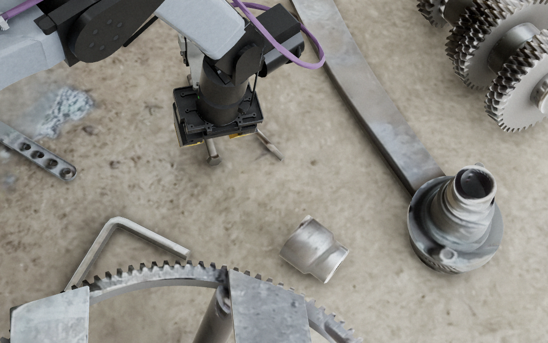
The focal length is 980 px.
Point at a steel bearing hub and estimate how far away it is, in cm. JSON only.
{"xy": [456, 221], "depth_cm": 120.5}
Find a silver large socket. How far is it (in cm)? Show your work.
Pixel: (306, 252)
Edge pixels: (292, 233), (338, 268)
Size in the image = √((338 - 292)² + (268 - 233)²) = 58 px
True size ≈ 7.1 cm
Distance from the camera = focal length · true size / size in the image = 980 · 7.1 / 58 = 120.0 cm
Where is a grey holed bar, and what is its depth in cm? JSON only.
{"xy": [18, 138], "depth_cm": 130.4}
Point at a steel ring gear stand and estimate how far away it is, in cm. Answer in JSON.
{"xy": [238, 298], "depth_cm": 92.4}
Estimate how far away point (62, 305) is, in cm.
90.5
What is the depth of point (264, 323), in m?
0.914
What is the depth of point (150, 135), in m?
1.336
